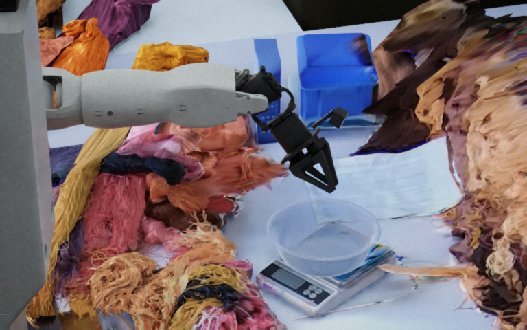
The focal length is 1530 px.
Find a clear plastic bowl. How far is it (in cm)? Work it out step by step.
Location: (331, 253)
Edge pixels: (268, 237), (379, 237)
Apparent size = 379 - 268 = 111 px
Physical size ≈ 19.5 cm
Depth = focal length * physical size / apparent size = 1530 * 19.5 / 111 = 268.8 cm
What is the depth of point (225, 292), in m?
2.626
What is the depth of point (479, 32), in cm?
343.1
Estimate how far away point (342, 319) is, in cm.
265.6
